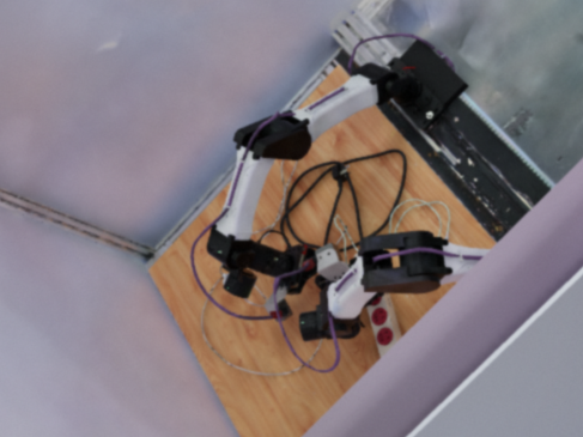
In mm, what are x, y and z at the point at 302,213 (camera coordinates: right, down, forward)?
(25, -11, 2323)

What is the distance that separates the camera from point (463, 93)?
7.068ft

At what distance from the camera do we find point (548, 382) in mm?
1030

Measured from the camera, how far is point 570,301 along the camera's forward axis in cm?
92.8

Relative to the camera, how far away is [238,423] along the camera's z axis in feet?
7.388

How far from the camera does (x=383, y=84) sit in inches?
82.73

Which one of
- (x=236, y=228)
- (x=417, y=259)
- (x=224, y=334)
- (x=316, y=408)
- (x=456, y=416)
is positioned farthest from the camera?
(x=224, y=334)

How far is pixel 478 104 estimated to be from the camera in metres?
2.124

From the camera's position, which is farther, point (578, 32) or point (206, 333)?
point (206, 333)

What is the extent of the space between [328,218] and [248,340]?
331mm

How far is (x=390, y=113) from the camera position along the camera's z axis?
7.469 ft

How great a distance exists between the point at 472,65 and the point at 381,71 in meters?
0.210

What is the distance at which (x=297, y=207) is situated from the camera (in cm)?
233.7

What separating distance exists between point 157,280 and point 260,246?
1.751 feet

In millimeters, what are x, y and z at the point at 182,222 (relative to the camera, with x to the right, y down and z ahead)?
(-278, 9, 2611)

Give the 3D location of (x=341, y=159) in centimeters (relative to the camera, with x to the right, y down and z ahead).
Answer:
(11.4, -13.3, 230.2)

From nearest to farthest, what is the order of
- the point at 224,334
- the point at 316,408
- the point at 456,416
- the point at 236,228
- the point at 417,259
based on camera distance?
the point at 456,416, the point at 417,259, the point at 236,228, the point at 316,408, the point at 224,334

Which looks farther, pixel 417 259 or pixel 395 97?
pixel 395 97

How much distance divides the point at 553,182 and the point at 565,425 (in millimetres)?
917

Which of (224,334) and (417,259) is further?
(224,334)

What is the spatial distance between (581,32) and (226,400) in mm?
1103

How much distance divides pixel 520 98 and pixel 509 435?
1.130 m

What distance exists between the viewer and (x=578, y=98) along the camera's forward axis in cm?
198.8
